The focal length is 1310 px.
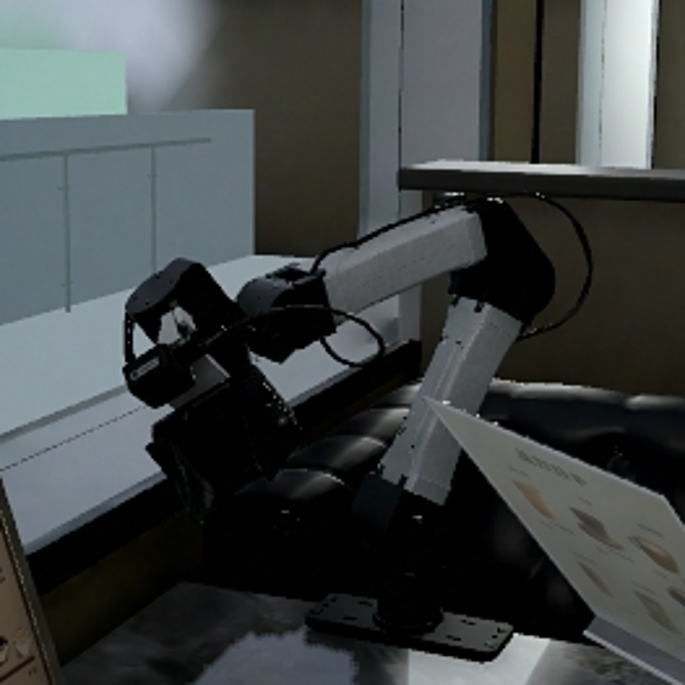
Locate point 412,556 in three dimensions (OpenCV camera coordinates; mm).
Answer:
(67, 200, 1245)

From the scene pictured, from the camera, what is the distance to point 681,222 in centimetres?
192.9

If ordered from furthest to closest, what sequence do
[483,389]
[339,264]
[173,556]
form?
[173,556] > [483,389] > [339,264]

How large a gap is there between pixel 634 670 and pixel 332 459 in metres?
0.513

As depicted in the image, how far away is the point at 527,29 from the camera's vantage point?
105.18 inches

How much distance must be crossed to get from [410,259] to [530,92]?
1.620 metres

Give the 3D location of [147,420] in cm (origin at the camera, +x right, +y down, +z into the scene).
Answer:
(-23.8, 9.4, 162.9)

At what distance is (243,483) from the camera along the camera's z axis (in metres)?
1.586

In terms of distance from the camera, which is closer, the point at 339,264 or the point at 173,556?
the point at 339,264

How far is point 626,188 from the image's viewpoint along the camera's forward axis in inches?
75.07

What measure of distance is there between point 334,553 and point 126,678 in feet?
1.027

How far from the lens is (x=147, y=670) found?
1243 millimetres

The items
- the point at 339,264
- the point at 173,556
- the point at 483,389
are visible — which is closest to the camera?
the point at 339,264

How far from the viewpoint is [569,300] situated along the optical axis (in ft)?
6.613

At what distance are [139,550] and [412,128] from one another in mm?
1332

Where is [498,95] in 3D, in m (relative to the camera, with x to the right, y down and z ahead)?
(0.302, -0.479, 2.506)

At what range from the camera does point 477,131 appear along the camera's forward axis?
2.449 m

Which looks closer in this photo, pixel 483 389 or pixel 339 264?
pixel 339 264

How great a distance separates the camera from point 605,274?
1.987 meters

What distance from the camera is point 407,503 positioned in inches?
49.16

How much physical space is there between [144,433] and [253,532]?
0.193 m

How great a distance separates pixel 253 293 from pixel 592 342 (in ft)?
3.172
